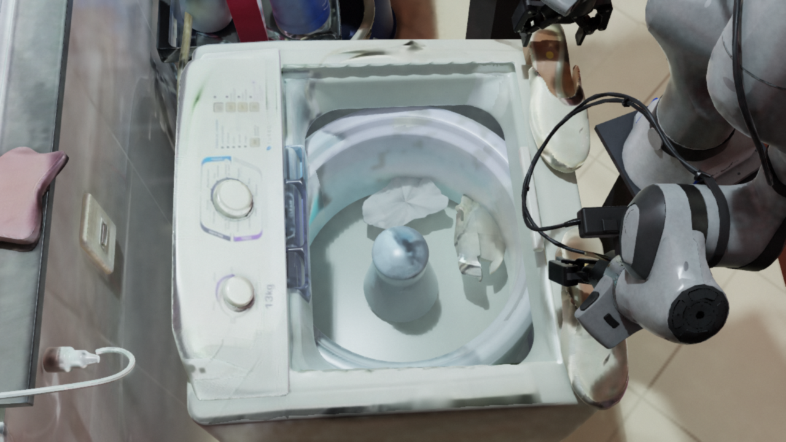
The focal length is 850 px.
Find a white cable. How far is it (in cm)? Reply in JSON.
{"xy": [68, 361], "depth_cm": 96.2}
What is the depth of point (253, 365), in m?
1.181
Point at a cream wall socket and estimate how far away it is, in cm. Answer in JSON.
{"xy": [88, 217], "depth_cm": 113.3}
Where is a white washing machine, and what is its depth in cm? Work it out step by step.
Location: (223, 147)
Edge pixels: (222, 52), (232, 398)
Apparent size = sqrt((232 - 222)^2 + (398 - 52)^2) = 346 px
True size ≈ 54.8 cm
Distance from the camera = focal length * true size / apparent size = 850 * 54.8 / 346 = 134.6 cm
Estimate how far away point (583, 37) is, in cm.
137.7
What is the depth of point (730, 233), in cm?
93.6
